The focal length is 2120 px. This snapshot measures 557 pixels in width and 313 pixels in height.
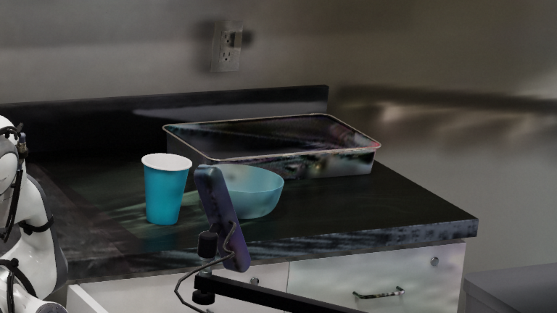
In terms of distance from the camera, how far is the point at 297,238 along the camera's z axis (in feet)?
13.164

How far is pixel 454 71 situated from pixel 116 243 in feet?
4.119

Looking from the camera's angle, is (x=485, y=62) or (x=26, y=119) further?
(x=485, y=62)

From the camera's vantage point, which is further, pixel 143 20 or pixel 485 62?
pixel 485 62

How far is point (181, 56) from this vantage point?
4478 millimetres

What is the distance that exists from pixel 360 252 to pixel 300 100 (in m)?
0.622

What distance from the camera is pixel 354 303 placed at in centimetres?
414.3

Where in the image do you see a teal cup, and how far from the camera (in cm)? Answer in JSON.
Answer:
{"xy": [164, 179], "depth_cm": 395.6}

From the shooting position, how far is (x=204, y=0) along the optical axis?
175.73 inches

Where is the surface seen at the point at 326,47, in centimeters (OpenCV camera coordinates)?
(10.4, -24.0, 465.9)

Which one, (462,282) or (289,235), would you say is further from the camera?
(462,282)

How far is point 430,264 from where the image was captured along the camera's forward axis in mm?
4210

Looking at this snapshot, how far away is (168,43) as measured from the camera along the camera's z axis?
4452 mm

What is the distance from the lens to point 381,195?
14.139 ft

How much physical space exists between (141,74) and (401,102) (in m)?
0.679

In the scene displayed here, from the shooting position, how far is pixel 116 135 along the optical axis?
4436mm

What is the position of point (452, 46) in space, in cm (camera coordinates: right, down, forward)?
(39.8, -25.2, 483.7)

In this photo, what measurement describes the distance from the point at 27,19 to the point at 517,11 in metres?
1.236
